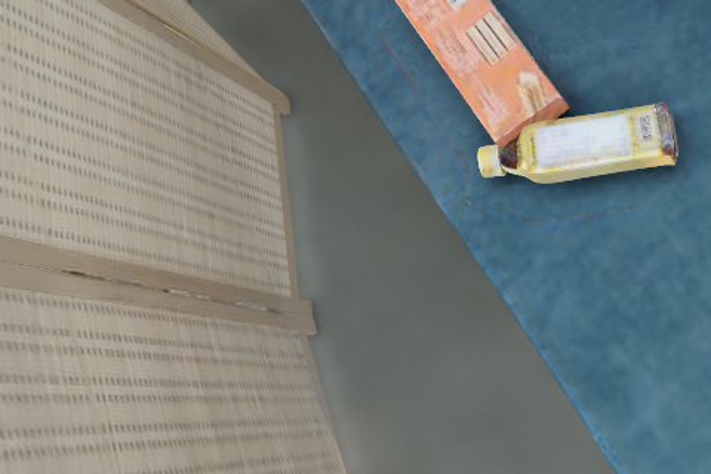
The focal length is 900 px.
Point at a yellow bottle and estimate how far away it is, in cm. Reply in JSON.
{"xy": [593, 134], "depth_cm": 92.9}
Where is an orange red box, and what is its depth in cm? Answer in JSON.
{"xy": [468, 40], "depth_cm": 102.4}
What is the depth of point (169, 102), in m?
1.596
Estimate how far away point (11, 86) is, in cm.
123.5
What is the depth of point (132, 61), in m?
1.521
